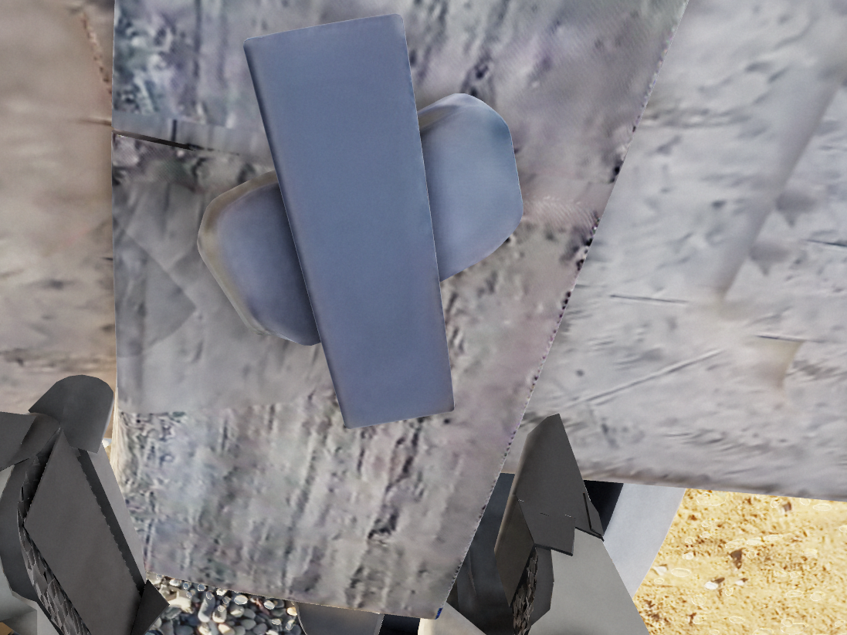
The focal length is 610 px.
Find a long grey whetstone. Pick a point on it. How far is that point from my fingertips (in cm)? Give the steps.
Where the fingertips would meet: pixel (326, 428), depth ≈ 12.8 cm
Long grey whetstone: pixel (323, 90), depth ≈ 18.9 cm
Ahead = object depth - fingertip depth = 18.9 - 12.8 = 6.1 cm
Right of the fingertips ≈ -0.3 cm
Down from the fingertips ≈ -9.6 cm
Total distance = √(ahead² + right² + down²) = √(6.1² + (-0.3)² + (-9.6)²) = 11.4 cm
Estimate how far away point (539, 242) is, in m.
0.261
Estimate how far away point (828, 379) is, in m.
0.352
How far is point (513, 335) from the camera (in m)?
0.281
